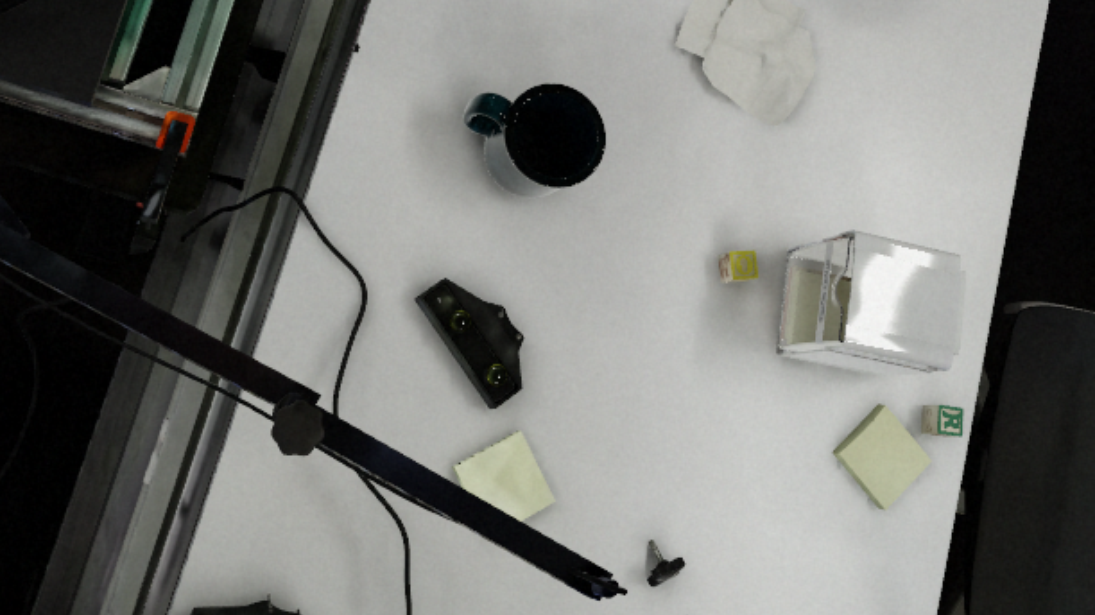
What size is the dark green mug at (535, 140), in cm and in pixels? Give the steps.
Actual span ≈ 12.6 cm
Edges: (484, 149), (605, 130)
Span in pixels = √((605 - 484)² + (149 - 130)²) = 122 px
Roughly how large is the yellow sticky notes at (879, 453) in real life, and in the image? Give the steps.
Actual span ≈ 8.2 cm
Edges: (856, 426), (907, 487)
Span in pixels = √((907 - 856)² + (487 - 426)²) = 80 px
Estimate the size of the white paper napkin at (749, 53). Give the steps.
Actual span ≈ 11.4 cm
Edges: (717, 33), (805, 89)
Span in pixels = √((805 - 717)² + (89 - 33)²) = 104 px
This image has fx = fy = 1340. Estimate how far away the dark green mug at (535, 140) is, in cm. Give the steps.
Depth = focal length · actual span / span in pixels = 1340 · 12.6 / 122 = 138.4 cm
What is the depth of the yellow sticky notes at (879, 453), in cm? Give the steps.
Depth = focal length · actual span / span in pixels = 1340 · 8.2 / 80 = 137.3 cm
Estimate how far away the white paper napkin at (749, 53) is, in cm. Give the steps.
Depth = focal length · actual span / span in pixels = 1340 · 11.4 / 104 = 146.9 cm
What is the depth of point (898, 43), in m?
1.506
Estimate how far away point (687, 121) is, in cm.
143.0
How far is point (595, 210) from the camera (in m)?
1.387
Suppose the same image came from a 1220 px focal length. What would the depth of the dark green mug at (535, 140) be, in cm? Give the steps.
Depth = focal length · actual span / span in pixels = 1220 · 12.6 / 122 = 126.0 cm
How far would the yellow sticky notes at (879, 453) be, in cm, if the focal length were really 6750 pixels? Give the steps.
Depth = focal length · actual span / span in pixels = 6750 · 8.2 / 80 = 691.9 cm
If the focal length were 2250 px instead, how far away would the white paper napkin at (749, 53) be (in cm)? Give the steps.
Depth = focal length · actual span / span in pixels = 2250 · 11.4 / 104 = 246.6 cm
